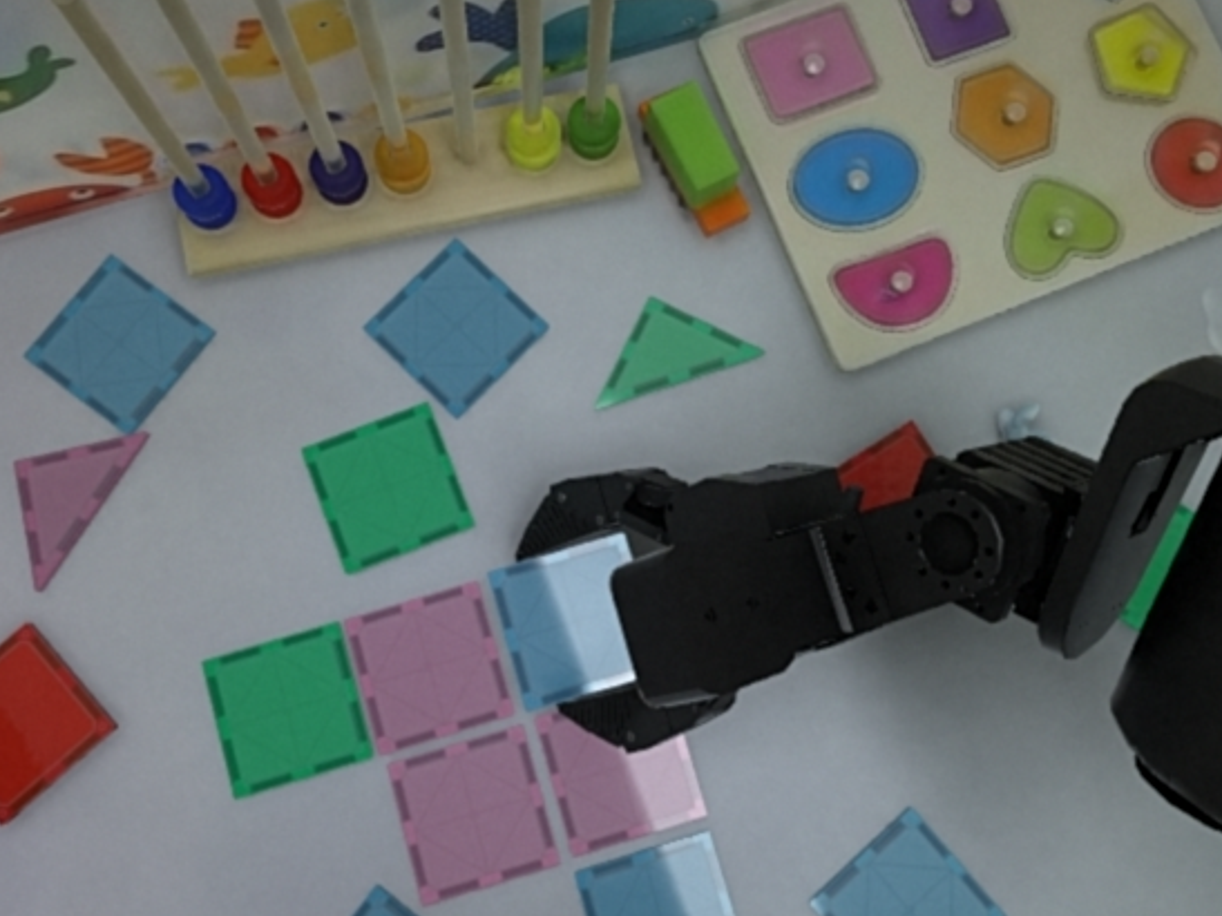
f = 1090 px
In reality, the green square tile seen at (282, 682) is 7.6 centimetres wide.
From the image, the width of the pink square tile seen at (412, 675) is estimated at 7.5 centimetres.
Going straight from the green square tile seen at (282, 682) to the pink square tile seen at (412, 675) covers 6.9 centimetres.
